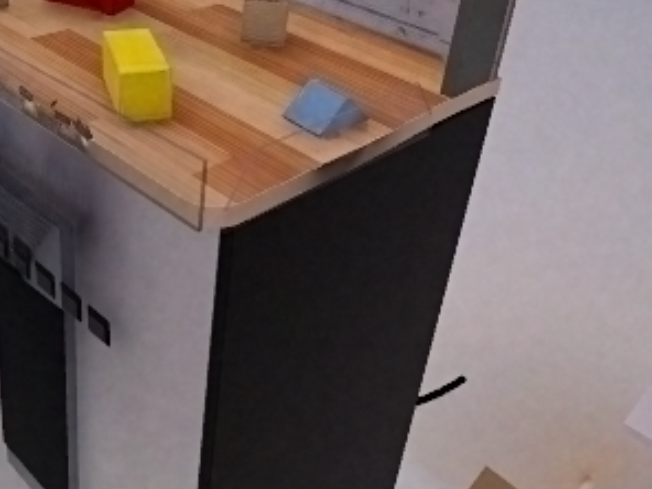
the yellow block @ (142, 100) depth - 425 mm
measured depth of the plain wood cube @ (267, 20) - 530 mm
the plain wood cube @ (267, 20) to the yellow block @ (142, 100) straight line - 139 mm
